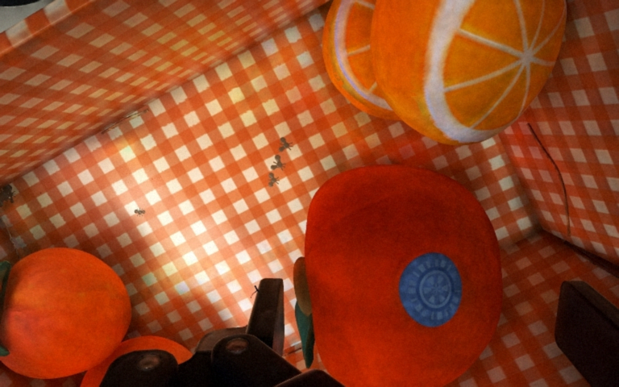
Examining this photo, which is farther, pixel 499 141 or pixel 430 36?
pixel 499 141

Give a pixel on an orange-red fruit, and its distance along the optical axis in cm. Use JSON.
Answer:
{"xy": [59, 294], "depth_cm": 18.2}

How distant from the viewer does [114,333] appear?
0.197 m

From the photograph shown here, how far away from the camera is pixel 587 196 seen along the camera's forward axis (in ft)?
0.595

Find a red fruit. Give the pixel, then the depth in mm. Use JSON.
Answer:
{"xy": [413, 297], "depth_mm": 148}

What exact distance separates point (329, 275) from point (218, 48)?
0.302ft

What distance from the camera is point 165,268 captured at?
22.7 cm

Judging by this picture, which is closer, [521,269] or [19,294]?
[19,294]

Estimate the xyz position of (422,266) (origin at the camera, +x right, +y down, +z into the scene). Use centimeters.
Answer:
(3.3, 2.2, 14.9)

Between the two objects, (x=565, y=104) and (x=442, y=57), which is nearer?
(x=442, y=57)

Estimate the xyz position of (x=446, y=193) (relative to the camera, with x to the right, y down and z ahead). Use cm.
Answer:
(4.4, 0.0, 16.3)

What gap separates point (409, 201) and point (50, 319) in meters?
0.131

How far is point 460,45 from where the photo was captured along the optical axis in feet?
0.399

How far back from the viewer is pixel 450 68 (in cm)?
12.5

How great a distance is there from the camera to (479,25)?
120 millimetres

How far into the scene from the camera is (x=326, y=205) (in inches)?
6.43

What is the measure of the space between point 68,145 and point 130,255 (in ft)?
0.177

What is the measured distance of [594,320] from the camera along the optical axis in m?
0.136

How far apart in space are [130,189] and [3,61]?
4.08 inches
